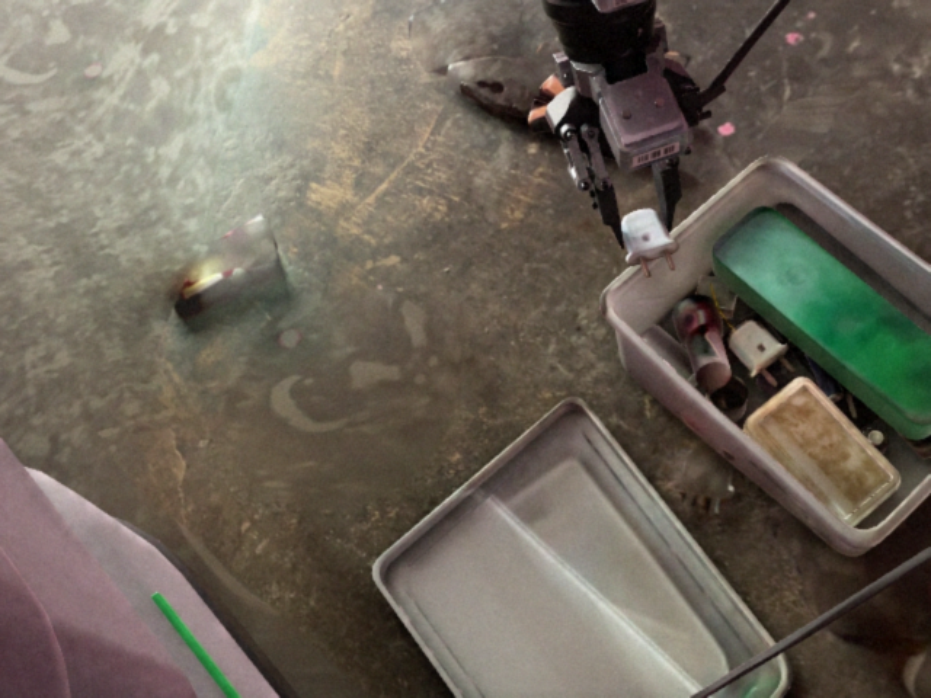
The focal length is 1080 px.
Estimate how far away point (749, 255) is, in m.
0.805
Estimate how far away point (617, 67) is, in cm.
64.0
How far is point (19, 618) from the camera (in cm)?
16.8
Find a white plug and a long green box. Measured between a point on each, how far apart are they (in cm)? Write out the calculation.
White plug: at (646, 247), depth ≈ 74.0 cm
Long green box: at (880, 341), depth ≈ 75.7 cm
Gap across the image ≈ 17.9 cm
Depth gap = 75.7 - 74.0 = 1.7 cm
Total distance = √(gap across the image² + depth gap²) = √(17.9² + 1.7²) = 18.0 cm
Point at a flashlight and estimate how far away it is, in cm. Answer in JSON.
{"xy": [698, 336], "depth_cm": 79.5}
